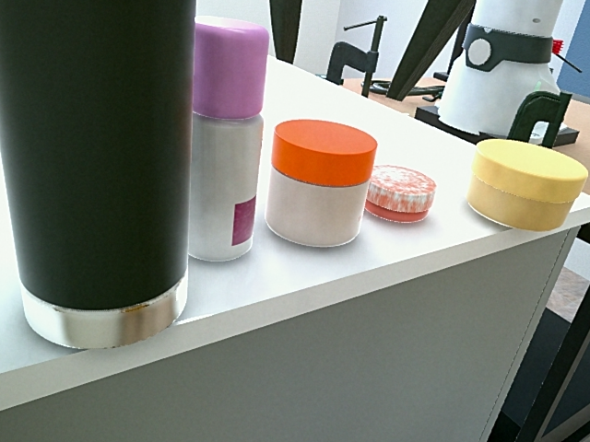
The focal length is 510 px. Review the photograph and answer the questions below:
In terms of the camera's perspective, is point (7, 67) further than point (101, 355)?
No

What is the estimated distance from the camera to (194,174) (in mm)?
236

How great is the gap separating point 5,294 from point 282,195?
5.39 inches

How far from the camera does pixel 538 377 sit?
1.12 m

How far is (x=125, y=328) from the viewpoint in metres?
0.19

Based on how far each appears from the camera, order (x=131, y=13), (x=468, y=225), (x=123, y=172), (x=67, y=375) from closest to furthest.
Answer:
1. (x=131, y=13)
2. (x=123, y=172)
3. (x=67, y=375)
4. (x=468, y=225)

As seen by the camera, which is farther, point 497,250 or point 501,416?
point 501,416

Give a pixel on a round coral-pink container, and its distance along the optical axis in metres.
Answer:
[405,202], 0.313 metres

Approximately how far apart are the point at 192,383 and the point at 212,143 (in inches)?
4.53

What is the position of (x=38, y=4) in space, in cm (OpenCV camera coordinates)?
(-6.8, -5.8, 13.7)

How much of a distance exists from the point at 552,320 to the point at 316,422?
1201 mm

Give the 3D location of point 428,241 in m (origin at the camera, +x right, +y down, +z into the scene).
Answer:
(0.082, 0.013, 0.311)

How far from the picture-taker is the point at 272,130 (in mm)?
710

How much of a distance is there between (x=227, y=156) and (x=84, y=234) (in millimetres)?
79

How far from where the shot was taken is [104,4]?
0.14 meters

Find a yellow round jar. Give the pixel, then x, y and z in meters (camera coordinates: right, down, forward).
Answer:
(546, 214), at (0.165, -0.005, 0.327)

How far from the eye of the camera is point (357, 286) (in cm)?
27.6

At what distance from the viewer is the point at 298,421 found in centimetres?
31.2

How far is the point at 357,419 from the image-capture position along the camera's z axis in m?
0.35
